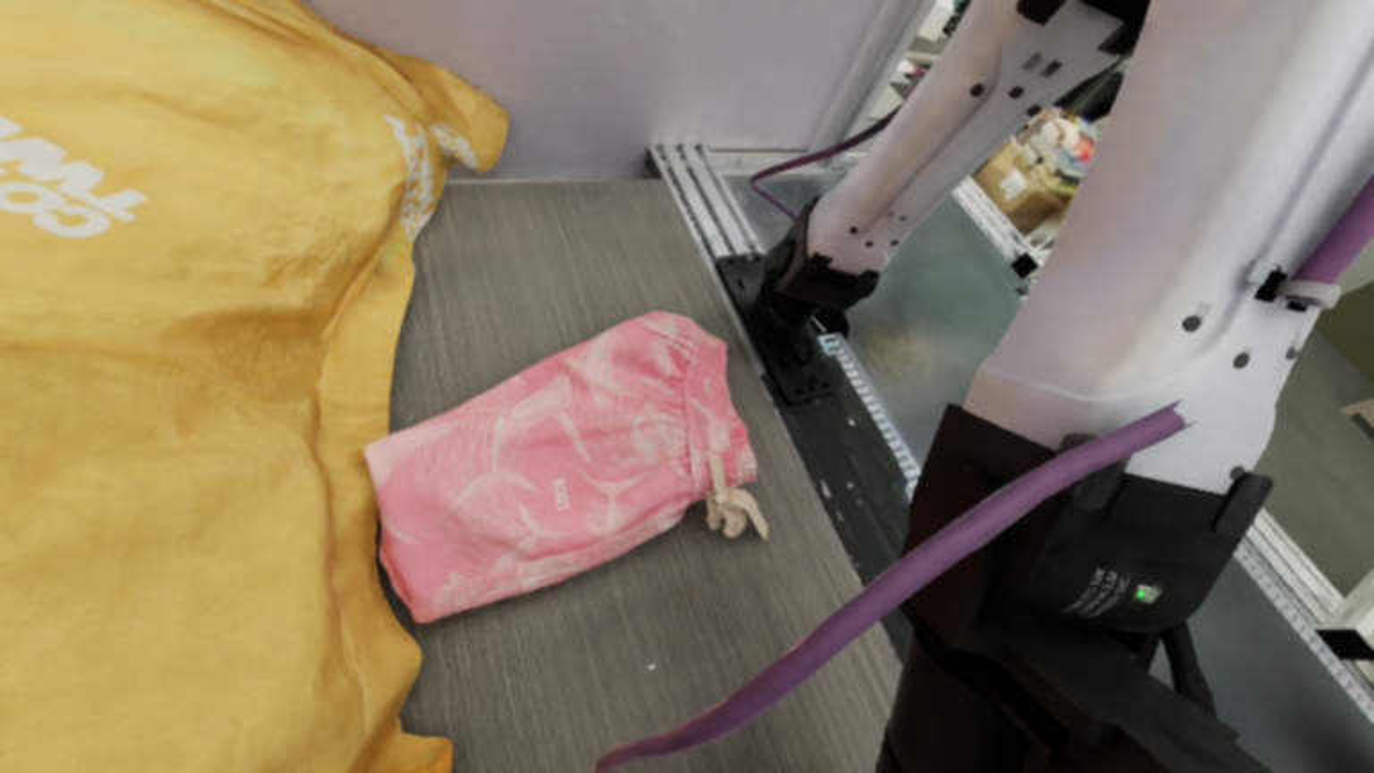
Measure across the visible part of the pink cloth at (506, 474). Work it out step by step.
Physical span ~ 26.8 cm
Edge pixels: (377, 506), (738, 418)
Span in pixels = sqrt((738 - 377)**2 + (506 - 418)**2) = 372 px
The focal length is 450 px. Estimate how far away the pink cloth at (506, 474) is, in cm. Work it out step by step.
Distance = focal length * physical span / span in pixels = 450 * 26.8 / 372 = 32.4 cm
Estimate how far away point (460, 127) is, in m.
0.48
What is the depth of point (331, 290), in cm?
33.2
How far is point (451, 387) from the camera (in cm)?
38.2
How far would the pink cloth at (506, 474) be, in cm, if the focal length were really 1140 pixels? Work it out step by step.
Distance = focal length * physical span / span in pixels = 1140 * 26.8 / 372 = 82.1 cm
